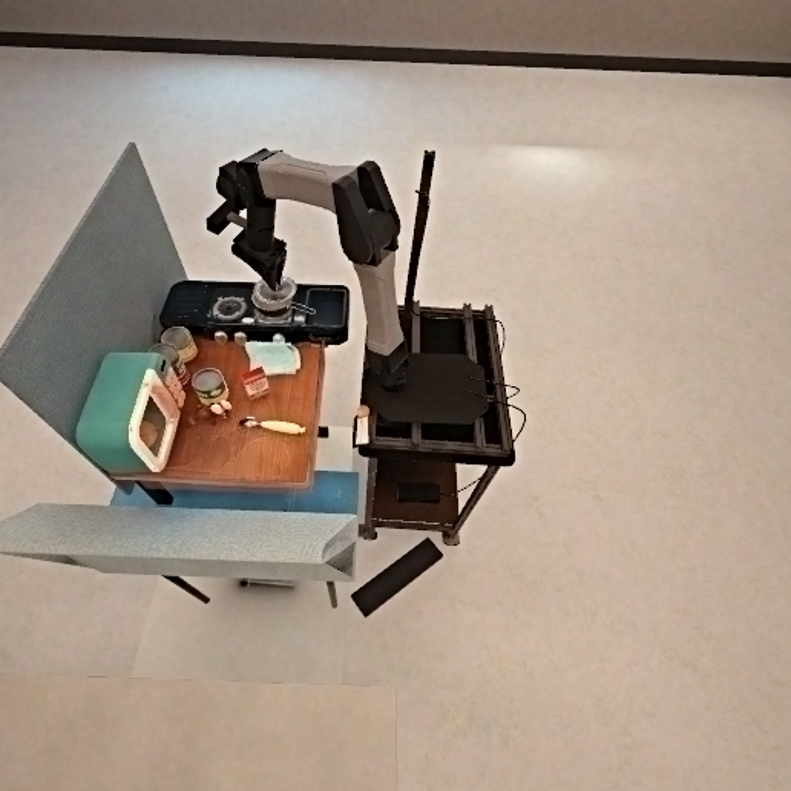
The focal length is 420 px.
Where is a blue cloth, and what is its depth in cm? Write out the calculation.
Location: (267, 354)
Edges: (250, 358), (300, 358)
Span in the image = 300 - 250 = 50 px
True span ≈ 12.0 cm
Distance = focal length · true span / span in the image = 420 · 12.0 / 50 = 100.8 cm
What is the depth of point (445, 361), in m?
0.993
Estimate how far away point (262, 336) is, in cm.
103.2
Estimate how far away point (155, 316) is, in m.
1.051
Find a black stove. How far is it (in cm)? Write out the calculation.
Location: (203, 313)
Edges: (162, 309), (349, 315)
Span in the image = √((349 - 162)² + (315 - 309)²) = 187 px
True span ≈ 46.7 cm
Distance = focal length · true span / span in the image = 420 · 46.7 / 187 = 104.9 cm
